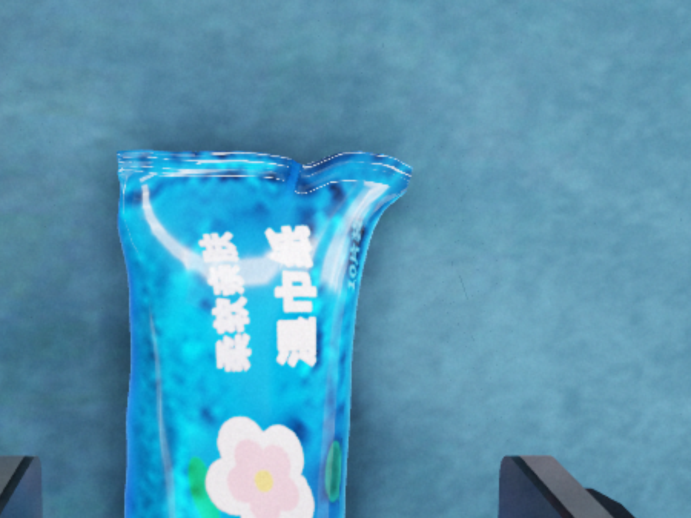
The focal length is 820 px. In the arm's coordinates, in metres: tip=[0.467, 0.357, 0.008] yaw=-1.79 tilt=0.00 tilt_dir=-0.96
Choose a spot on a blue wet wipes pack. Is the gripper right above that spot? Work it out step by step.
Blue wet wipes pack: pixel (201, 245)
Going straight down, the gripper lands at: (259, 420)
Error right in the image ≈ -0.012 m
Error up in the image ≈ 0.036 m
Image right, in the arm's axes = (cos(yaw), sin(yaw)) = (cos(-1.79), sin(-1.79)) = (-0.217, -0.976)
Image up, in the arm's axes = (-sin(yaw), cos(yaw)) = (0.976, -0.217)
Move = error right × image right + error up × image up = -0.012 × (-0.217, -0.976) + 0.036 × (0.976, -0.217) = (0.038, 0.004) m
New position = tip + move = (0.467, 0.357) + (0.038, 0.004) = (0.505, 0.361) m
Length of the move = √(0.038² + 0.004²) = 0.038 m
Lined up (within 0.02 m)? 0.038 ≥ 0.02, so no
